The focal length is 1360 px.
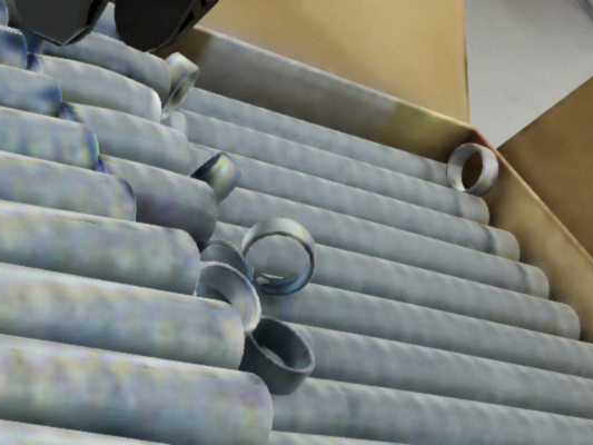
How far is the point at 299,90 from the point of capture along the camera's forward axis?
43.3 cm

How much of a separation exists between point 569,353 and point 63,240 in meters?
0.19

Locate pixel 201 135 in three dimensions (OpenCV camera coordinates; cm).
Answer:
(-2.7, -2.5, 38.2)

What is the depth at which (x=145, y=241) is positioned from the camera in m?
0.27

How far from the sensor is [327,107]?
17.42 inches

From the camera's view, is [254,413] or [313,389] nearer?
[254,413]

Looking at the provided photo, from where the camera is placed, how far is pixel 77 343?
0.24 metres

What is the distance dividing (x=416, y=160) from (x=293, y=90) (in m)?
0.06

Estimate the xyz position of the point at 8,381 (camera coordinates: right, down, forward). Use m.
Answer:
(-0.047, 0.026, 0.220)

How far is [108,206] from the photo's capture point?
0.28 metres

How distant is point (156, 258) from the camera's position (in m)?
0.27

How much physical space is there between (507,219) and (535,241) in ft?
0.05

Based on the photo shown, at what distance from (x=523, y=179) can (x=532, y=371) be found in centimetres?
10.8

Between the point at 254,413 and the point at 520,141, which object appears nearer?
the point at 254,413

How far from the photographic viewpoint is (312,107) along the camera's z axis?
0.44 meters

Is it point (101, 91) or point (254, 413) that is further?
point (101, 91)

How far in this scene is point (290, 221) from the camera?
1.054ft

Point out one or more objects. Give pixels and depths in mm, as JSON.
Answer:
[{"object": "silver ring", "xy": [303, 278], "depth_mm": 324}]
